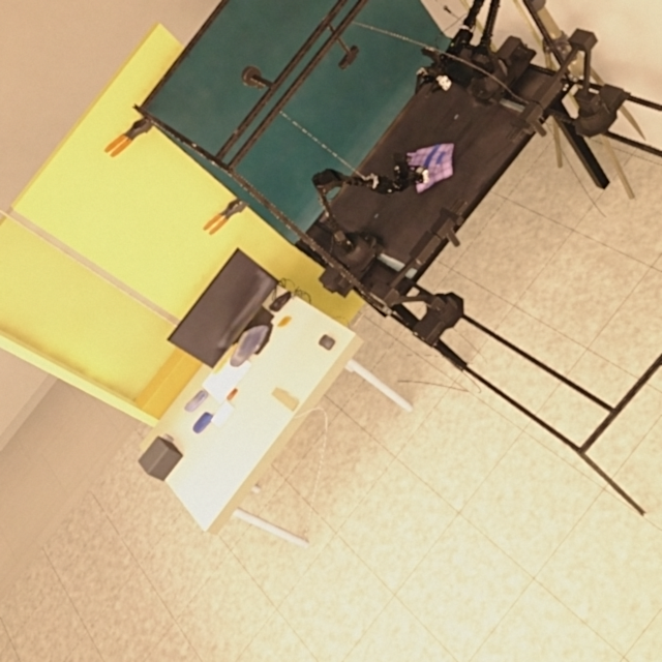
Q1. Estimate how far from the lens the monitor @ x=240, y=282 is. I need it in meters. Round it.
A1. 3.9 m

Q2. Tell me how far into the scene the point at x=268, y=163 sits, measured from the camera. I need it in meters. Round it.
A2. 3.8 m

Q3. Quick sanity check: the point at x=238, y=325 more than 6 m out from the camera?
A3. No

